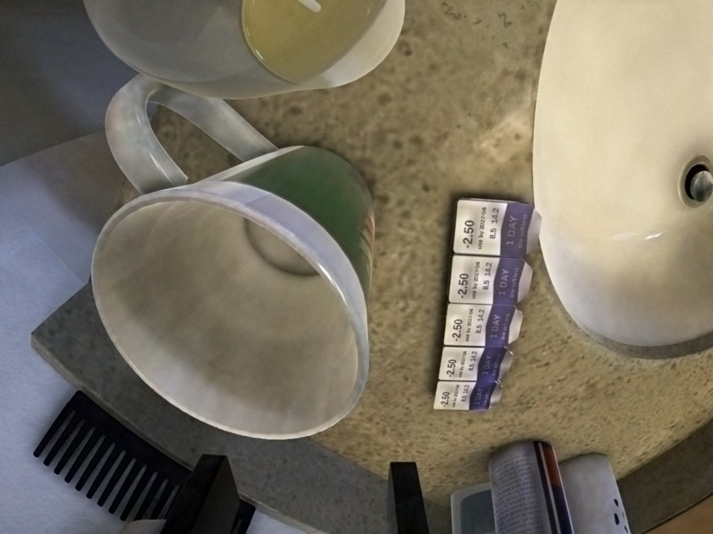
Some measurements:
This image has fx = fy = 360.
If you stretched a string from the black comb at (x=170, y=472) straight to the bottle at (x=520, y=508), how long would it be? 25.3 cm
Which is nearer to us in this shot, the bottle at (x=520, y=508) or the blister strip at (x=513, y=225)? The blister strip
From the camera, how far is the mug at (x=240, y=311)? 16.6 cm
